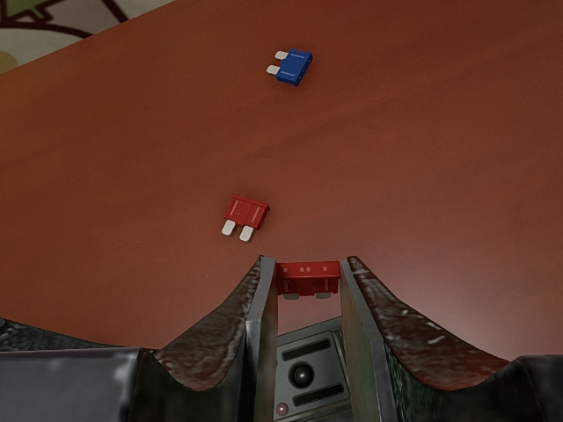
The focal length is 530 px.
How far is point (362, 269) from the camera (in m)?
0.130
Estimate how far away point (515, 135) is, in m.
0.234
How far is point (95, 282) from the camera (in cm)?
25.8
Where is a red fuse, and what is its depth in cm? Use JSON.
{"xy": [288, 282], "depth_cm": 15.1}
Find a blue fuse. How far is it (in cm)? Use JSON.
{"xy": [291, 63], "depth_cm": 27.6}
